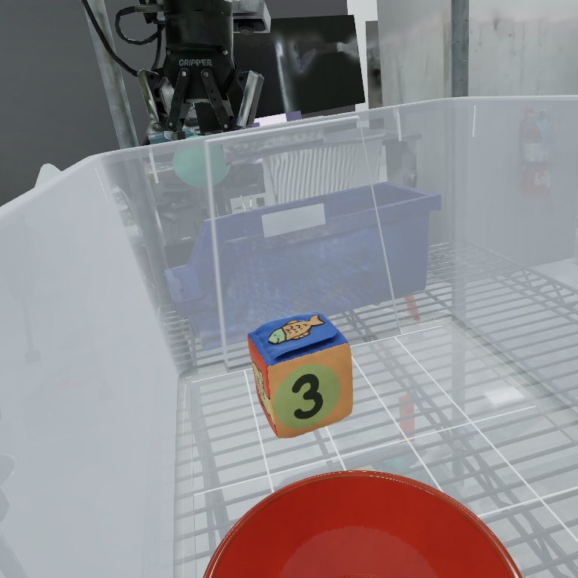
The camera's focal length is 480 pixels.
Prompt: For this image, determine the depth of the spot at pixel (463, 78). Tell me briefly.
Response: 2.4 ft, roughly.

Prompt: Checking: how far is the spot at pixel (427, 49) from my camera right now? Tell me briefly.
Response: The spot at pixel (427, 49) sits about 7.0 ft away.

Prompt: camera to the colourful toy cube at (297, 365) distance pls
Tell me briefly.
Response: It's 1.3 ft away.

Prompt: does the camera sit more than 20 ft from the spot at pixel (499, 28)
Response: no

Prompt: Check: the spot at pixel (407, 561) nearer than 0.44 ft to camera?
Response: no

